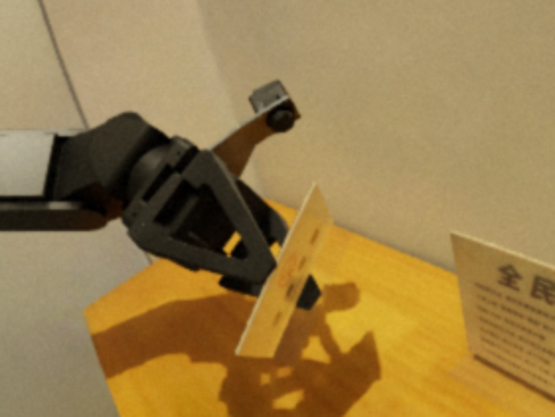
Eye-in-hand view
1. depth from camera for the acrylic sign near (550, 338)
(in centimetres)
21.5 cm or so.
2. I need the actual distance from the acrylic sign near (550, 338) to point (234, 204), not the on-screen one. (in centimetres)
approx 18.8 cm
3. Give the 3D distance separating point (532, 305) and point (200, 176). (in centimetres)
It comes to 19.4 cm.
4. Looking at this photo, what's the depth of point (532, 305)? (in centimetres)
21.8 cm, roughly.
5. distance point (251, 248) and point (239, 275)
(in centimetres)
Best guess: 1.6 cm.
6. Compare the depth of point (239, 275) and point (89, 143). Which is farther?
Looks like point (89, 143).
